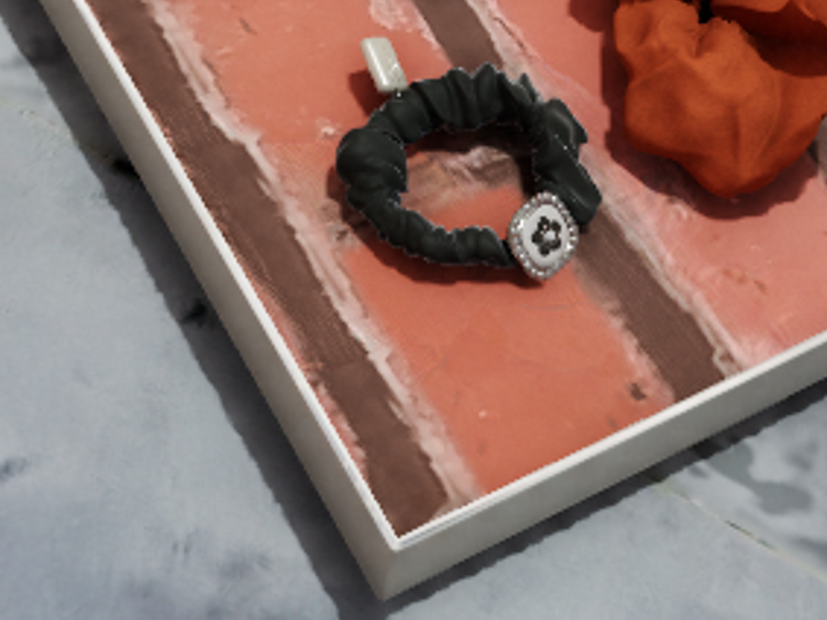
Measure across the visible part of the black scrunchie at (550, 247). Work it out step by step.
Real size ~ 7.3 cm
Edges: (342, 135), (601, 195)
Size in pixels = sqrt((601 - 342)**2 + (195 - 135)**2) = 266 px
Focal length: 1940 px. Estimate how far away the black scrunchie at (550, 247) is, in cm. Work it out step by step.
Depth = focal length * real size / size in pixels = 1940 * 7.3 / 266 = 53.2 cm
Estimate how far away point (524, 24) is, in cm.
55.7
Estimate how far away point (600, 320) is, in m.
0.51
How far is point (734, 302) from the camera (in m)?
0.52
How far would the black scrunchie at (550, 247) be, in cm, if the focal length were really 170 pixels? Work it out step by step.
Depth = focal length * real size / size in pixels = 170 * 7.3 / 266 = 4.7 cm
